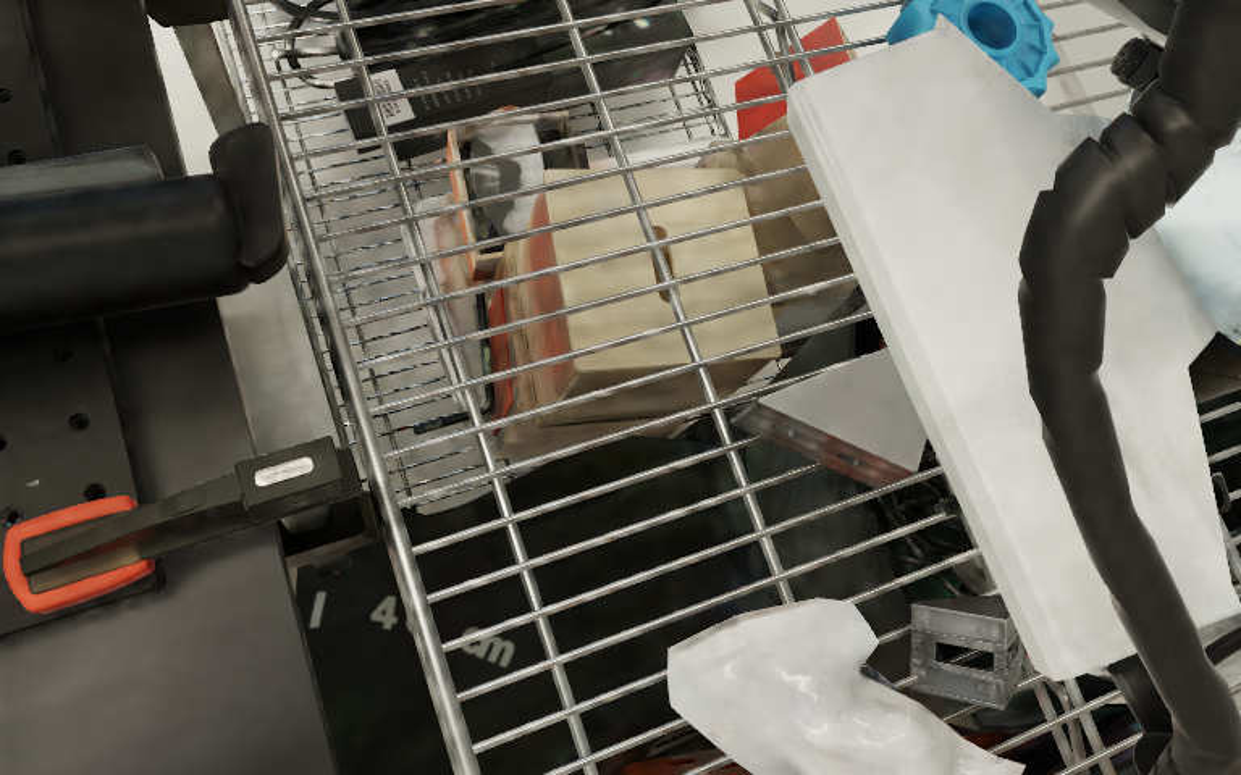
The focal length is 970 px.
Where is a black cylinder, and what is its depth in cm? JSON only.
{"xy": [134, 246], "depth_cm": 30.6}
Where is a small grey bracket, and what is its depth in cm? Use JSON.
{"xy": [996, 688], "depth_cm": 39.9}
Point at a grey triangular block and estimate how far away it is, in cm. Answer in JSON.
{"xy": [870, 407], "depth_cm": 40.6}
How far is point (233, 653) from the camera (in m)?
0.328
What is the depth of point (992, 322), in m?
0.194
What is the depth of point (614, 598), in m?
0.701
